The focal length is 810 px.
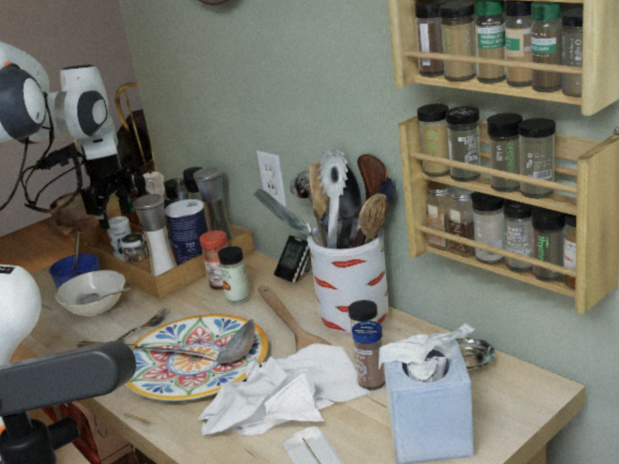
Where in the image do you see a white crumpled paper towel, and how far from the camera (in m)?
[303,377], 1.303 m

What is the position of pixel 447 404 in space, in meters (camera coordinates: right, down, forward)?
(0.194, 0.242, 1.133)

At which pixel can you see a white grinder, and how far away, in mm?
(158, 242), 1702 mm

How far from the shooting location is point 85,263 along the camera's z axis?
6.063 feet

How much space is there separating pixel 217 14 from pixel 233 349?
27.01 inches

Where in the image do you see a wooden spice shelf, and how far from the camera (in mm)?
(592,221), 1078 mm

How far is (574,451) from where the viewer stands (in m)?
1.38

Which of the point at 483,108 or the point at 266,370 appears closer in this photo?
the point at 483,108

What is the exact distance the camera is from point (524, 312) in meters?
1.34

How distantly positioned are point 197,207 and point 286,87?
349 millimetres

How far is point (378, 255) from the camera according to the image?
1.46 m

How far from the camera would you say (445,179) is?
1.26 meters

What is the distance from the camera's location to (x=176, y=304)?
1.68m

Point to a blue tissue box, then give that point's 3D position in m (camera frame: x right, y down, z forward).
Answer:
(413, 399), at (0.145, 0.233, 1.127)

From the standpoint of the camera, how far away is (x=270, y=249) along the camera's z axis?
6.001ft

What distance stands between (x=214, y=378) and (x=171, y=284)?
1.186 feet

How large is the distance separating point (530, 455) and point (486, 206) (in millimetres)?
380

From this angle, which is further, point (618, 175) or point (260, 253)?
point (260, 253)

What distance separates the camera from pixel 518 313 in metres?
1.35

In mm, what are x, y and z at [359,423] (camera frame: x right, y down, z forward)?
(79, 301, 1271)

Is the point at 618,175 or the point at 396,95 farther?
the point at 396,95
